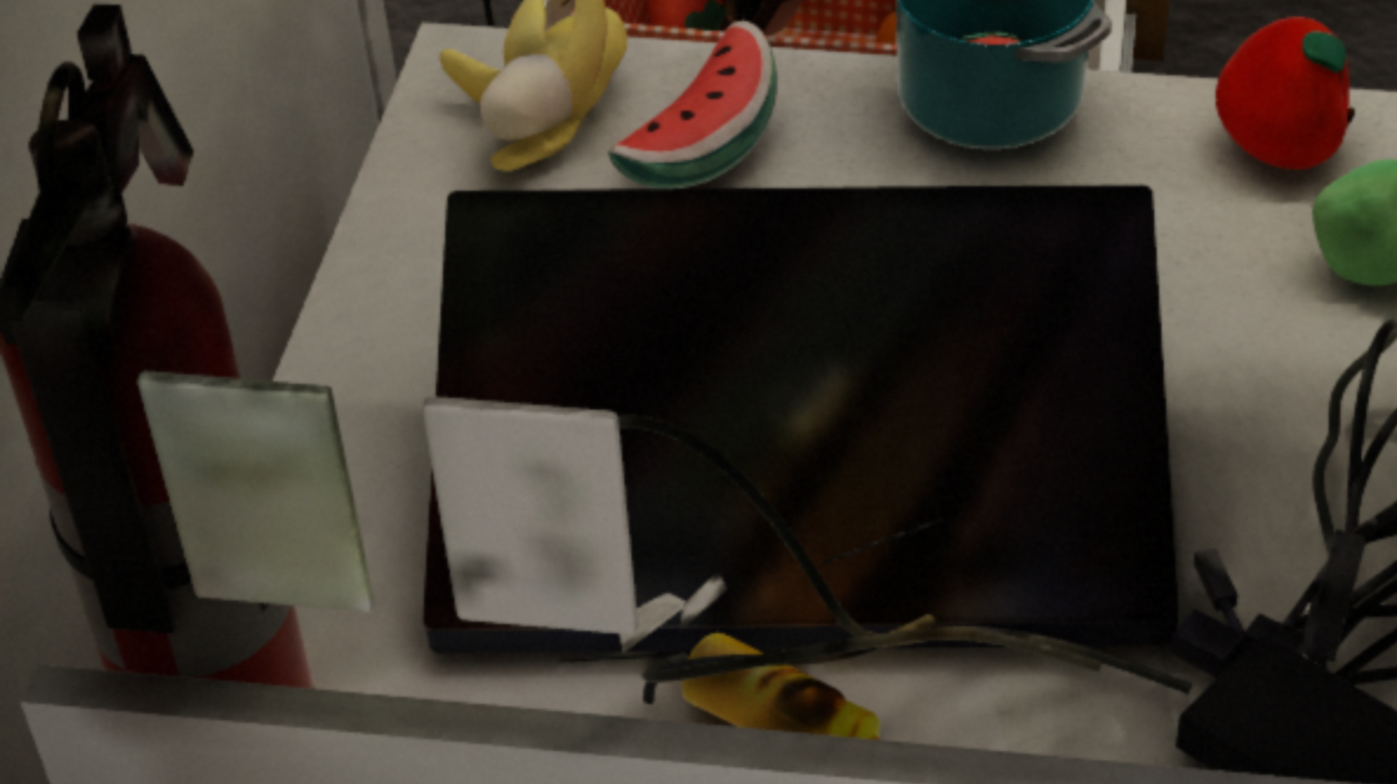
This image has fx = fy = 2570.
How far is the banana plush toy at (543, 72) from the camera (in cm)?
143.5
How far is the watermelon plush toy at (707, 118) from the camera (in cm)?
148.9
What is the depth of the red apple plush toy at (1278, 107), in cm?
142.0
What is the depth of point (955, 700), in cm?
119.0
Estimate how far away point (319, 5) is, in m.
1.605
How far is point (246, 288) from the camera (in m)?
1.509
